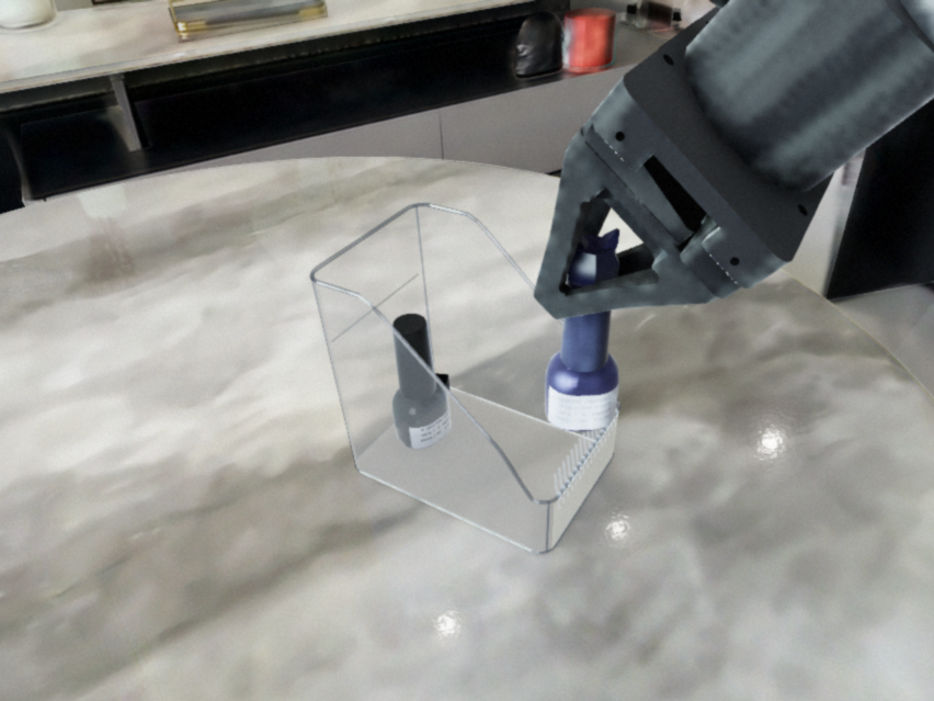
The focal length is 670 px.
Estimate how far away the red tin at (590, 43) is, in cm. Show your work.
True size: about 11.1 cm
Edges: (590, 7), (590, 66)
Size in pixels = 66 - 7 = 59 px
Depth = focal length * true size / size in pixels = 670 * 11.1 / 59 = 126.1 cm
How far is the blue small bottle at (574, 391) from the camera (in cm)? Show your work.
True size: about 3.3 cm
Edges: (544, 389), (618, 394)
Size in pixels = sqrt((618 - 544)^2 + (394 - 389)^2) = 74 px
Depth = focal length * true size / size in pixels = 670 * 3.3 / 74 = 29.9 cm
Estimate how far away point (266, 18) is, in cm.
96.9
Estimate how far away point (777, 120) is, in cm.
17.5
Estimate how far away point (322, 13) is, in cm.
100.6
